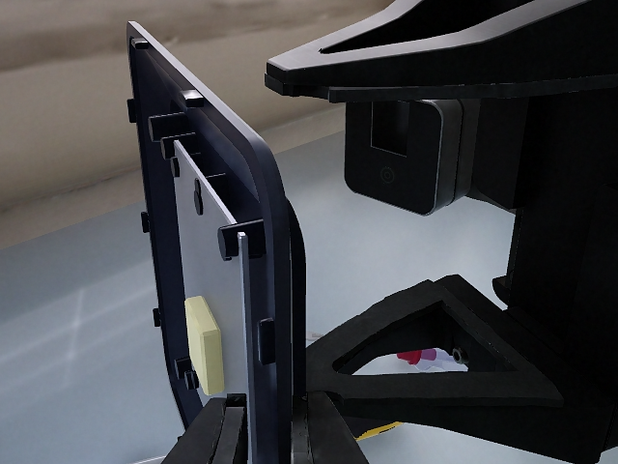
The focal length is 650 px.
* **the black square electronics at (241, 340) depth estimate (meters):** 0.107
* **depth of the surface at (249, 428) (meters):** 0.114
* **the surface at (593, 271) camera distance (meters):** 0.161
